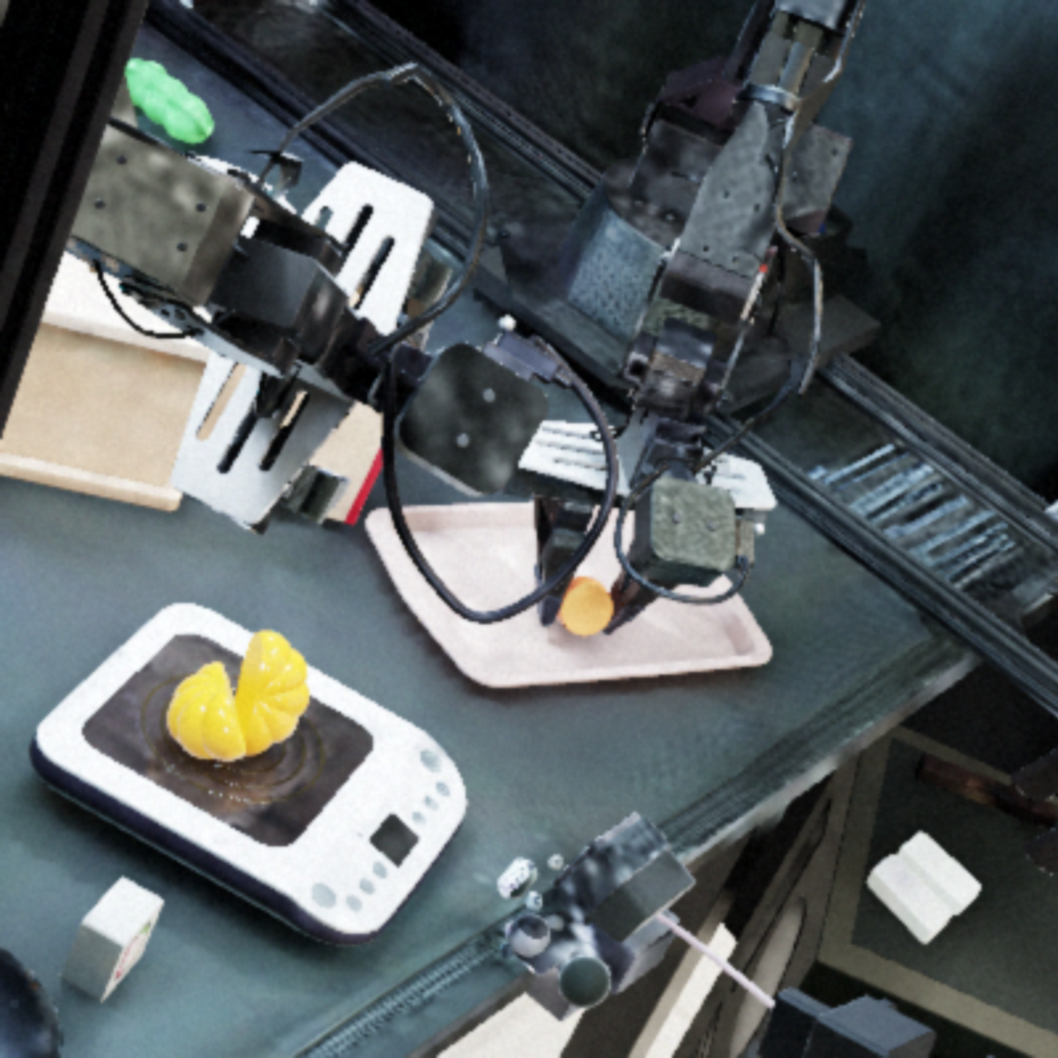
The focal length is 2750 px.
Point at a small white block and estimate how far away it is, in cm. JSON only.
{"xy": [107, 935], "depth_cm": 117.3}
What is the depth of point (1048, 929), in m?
1.85
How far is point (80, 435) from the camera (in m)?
1.45
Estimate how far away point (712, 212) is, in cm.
141.9
